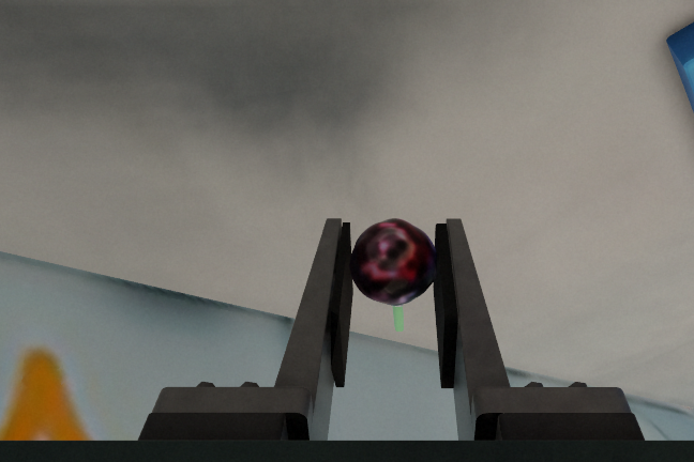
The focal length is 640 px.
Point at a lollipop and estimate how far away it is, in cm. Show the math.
Pixel: (382, 271)
Edge pixels: (371, 299), (416, 226)
Size in the image = sqrt((416 - 371)**2 + (299 - 226)**2) = 86 px
Actual size ~ 2.3 cm
Depth = focal length * actual size / size in the image = 640 * 2.3 / 86 = 17.1 cm
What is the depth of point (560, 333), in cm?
43.0
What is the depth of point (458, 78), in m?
0.219
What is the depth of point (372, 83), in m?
0.212
